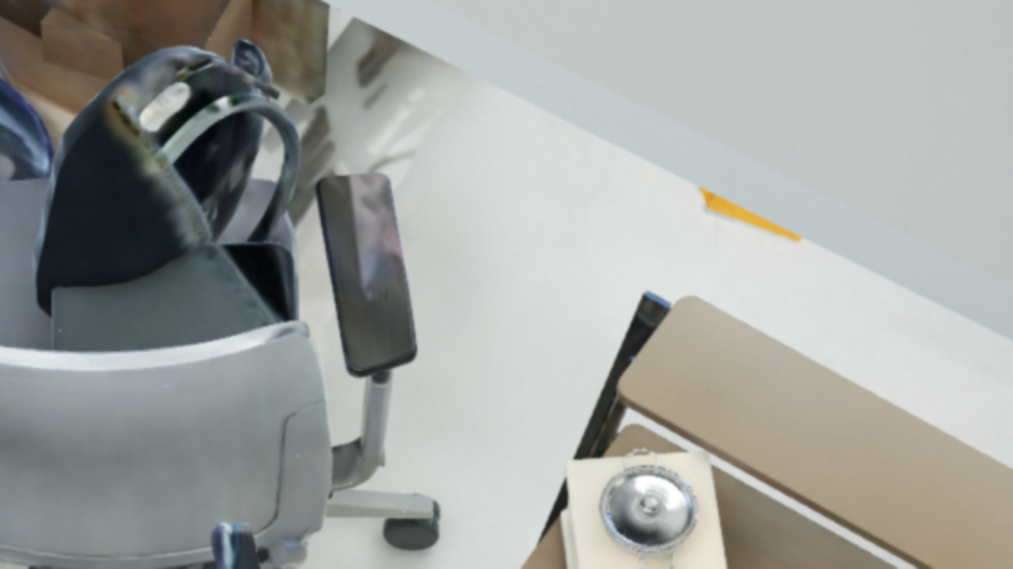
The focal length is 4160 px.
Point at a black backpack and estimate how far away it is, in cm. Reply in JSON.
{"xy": [124, 215], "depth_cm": 448.2}
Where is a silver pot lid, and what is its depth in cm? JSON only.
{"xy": [629, 512], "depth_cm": 418.0}
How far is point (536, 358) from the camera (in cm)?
528.0
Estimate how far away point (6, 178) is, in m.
5.335
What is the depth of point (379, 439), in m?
4.684
